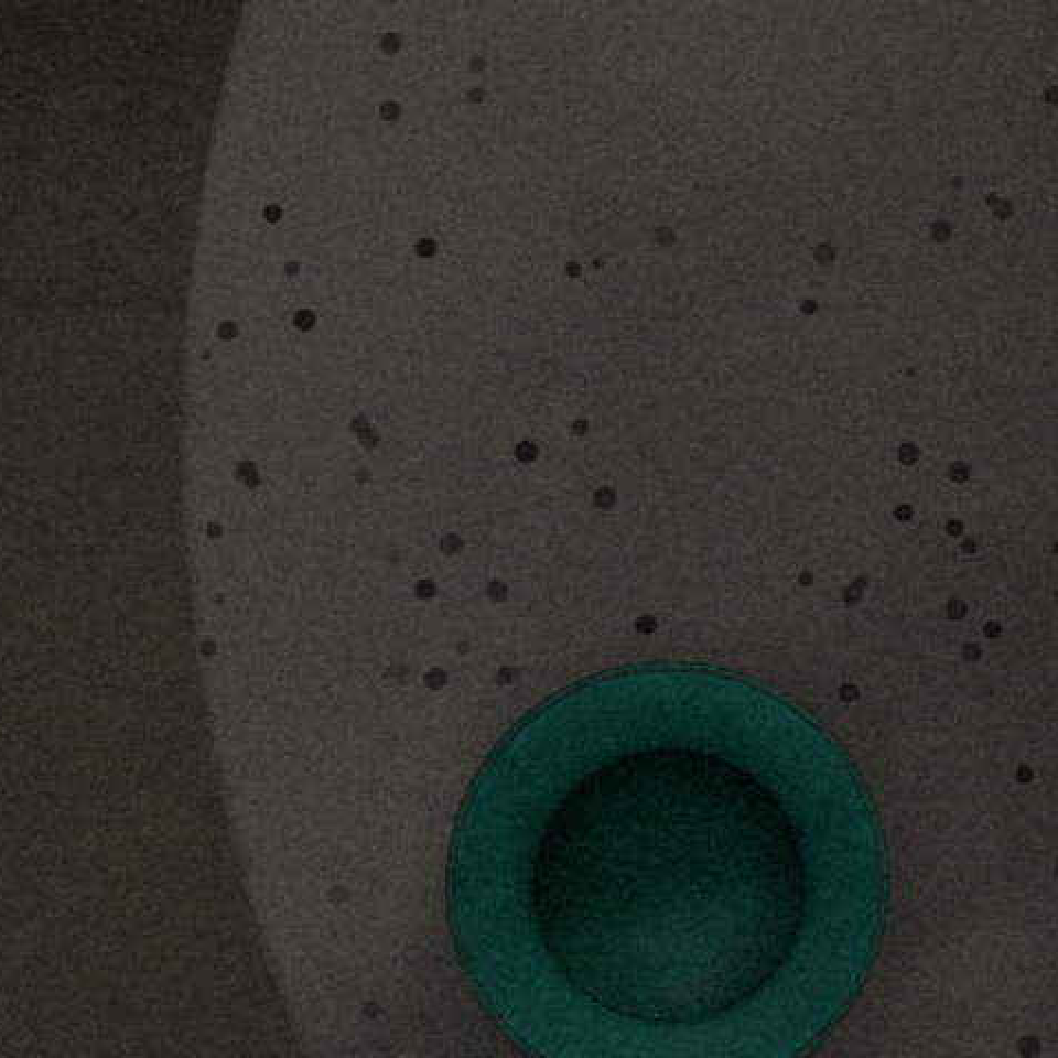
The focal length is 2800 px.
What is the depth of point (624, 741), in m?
0.356
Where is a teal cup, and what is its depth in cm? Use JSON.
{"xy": [704, 922], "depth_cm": 36.8}
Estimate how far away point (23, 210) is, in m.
0.981
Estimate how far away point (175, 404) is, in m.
0.968
